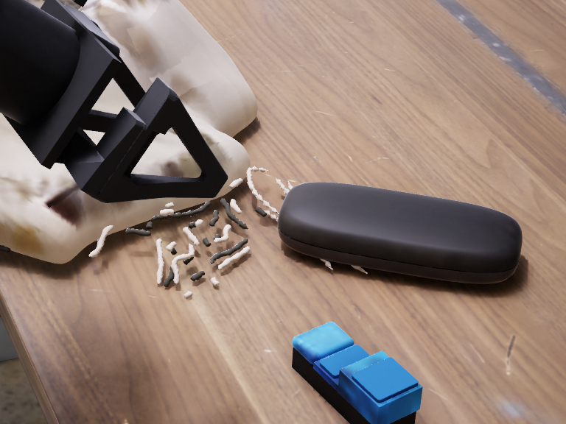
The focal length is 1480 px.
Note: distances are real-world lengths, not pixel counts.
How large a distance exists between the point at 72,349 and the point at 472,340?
246mm

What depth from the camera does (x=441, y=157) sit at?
108.8 cm

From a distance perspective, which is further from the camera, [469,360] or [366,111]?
[366,111]

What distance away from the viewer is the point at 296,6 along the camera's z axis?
1.275 meters

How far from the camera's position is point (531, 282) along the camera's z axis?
38.18 inches

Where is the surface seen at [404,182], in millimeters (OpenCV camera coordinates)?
(87, -21, 1059)

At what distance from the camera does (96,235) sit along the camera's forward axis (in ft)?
3.169

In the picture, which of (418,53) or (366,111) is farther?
(418,53)

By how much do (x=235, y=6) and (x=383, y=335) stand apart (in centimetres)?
44.5

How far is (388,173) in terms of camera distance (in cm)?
106.8

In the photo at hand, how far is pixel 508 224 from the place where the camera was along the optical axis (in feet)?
3.175

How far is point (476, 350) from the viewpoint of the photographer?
91.1cm

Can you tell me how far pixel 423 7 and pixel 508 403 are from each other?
1.648ft

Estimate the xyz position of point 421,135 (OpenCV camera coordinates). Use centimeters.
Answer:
(10.4, -5.8, 111.2)

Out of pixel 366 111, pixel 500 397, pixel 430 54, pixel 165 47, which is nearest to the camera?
pixel 500 397

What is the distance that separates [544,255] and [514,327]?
8.2cm

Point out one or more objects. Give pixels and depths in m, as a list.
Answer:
- black glasses case (382,232): 0.955 m

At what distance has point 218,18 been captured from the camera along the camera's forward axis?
1.251 meters
